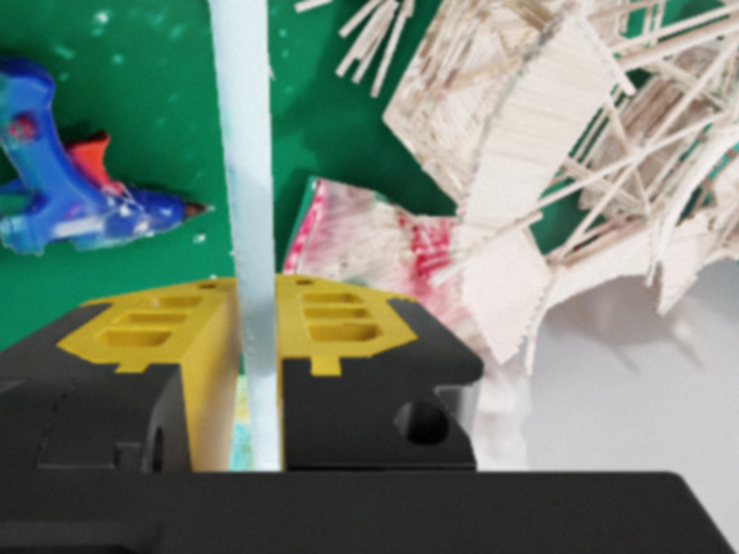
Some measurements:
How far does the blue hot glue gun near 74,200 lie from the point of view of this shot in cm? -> Close to 28.3 centimeters.
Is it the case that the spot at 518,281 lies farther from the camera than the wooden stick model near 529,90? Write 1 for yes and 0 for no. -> 1
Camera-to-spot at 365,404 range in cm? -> 7.2 centimeters from the camera.
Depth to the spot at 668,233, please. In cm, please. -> Depth: 52.5 centimeters.
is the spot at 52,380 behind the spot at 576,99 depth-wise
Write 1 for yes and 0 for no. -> 0
